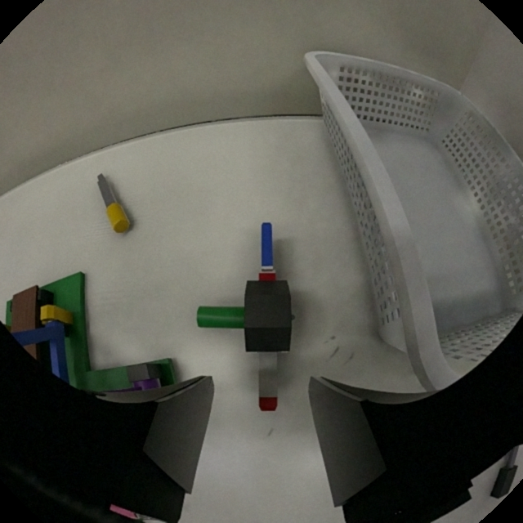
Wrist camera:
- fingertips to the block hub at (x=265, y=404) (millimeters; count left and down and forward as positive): [-4, 41, 7]
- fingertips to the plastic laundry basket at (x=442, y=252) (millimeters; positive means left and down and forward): [-198, -23, 113]
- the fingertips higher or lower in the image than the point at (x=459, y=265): lower
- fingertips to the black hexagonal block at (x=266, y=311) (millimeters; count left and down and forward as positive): [-4, -12, 36]
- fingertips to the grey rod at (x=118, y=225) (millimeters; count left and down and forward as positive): [142, -47, 123]
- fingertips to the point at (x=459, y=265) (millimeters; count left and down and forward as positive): [-222, -11, 100]
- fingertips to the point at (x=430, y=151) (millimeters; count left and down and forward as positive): [-265, -145, 240]
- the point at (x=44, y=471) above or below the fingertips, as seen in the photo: below
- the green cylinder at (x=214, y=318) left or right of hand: left
